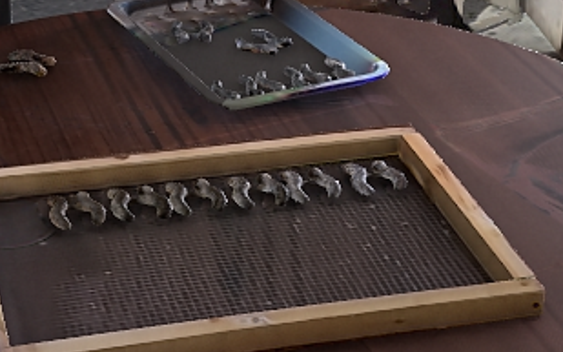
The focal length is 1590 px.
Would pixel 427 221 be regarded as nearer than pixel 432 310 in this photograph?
No

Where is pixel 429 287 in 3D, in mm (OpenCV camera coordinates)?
(118, 89, 1271)

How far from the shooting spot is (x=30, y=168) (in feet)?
4.538

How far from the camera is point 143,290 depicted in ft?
4.099

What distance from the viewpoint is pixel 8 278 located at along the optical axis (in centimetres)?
126.2

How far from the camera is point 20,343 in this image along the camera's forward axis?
117.8 centimetres

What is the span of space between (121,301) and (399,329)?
8.55 inches

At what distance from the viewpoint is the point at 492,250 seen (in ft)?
4.206

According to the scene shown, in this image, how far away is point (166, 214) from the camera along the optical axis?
4.417 ft

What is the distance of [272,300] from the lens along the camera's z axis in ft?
4.083

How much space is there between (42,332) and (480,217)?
381mm

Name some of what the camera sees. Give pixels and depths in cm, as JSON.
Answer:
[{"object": "metal tray", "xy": [208, 2], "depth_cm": 179.6}]

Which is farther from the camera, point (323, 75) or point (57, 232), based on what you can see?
point (323, 75)

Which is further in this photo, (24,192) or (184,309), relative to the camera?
(24,192)

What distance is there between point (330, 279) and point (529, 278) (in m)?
0.156

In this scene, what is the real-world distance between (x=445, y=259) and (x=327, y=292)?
11.4cm

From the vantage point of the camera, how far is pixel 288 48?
1692 mm

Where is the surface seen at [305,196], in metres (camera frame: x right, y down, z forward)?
(0.021, 0.017, 1.382)
